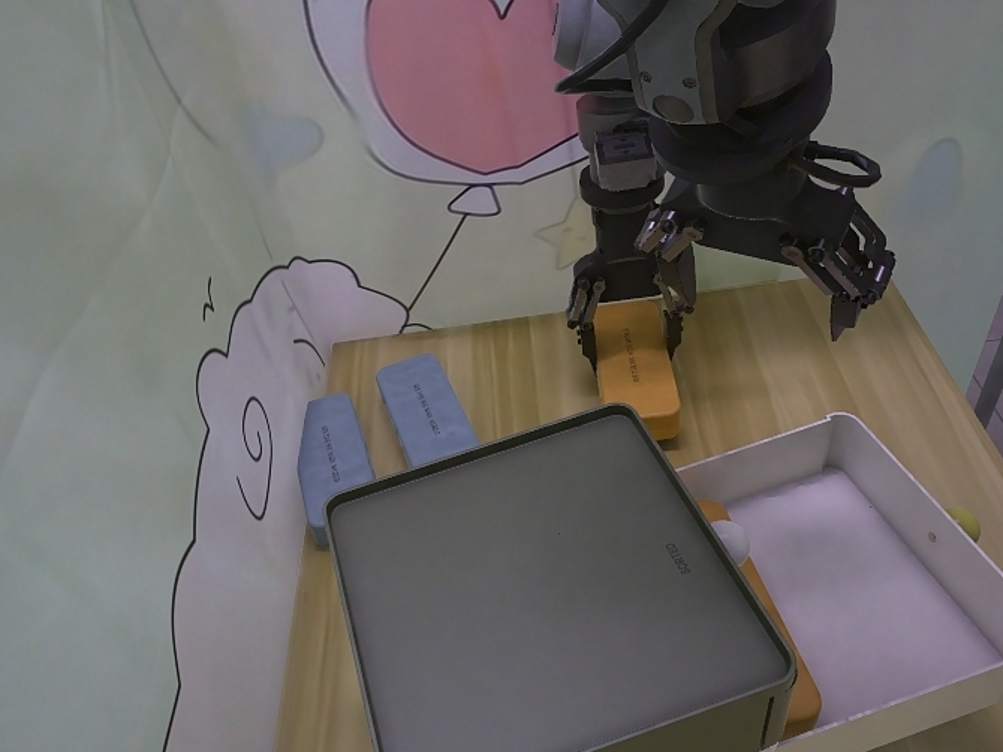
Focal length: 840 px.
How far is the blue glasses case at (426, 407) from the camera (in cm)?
80.4
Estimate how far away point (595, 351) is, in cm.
79.0
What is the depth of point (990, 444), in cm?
71.1
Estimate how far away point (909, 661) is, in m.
0.519
